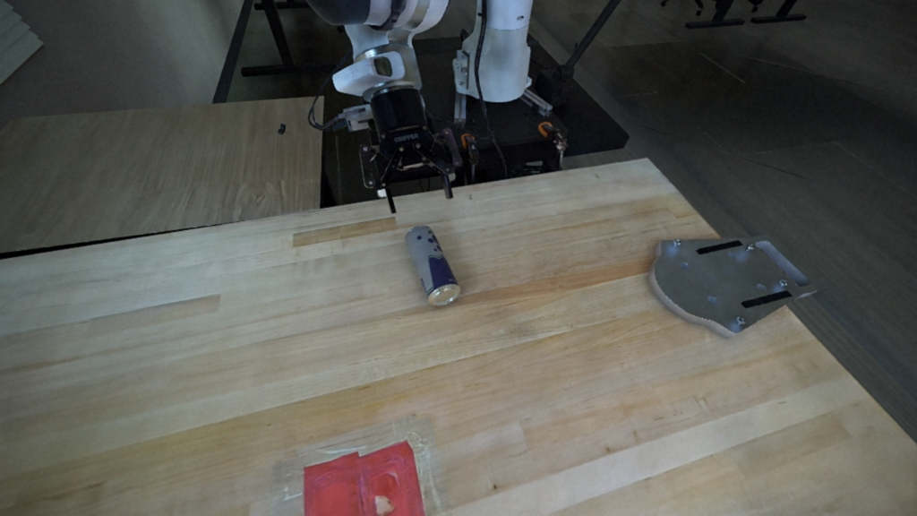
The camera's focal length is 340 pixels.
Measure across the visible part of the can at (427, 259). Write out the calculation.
Physical span: about 14.2 cm
Endpoints: (413, 227), (448, 303)
Apparent span = sqrt((448 - 413)^2 + (303 - 227)^2) = 84 px
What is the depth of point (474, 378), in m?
0.482
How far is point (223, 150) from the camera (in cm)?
78.1
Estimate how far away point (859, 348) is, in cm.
133.7
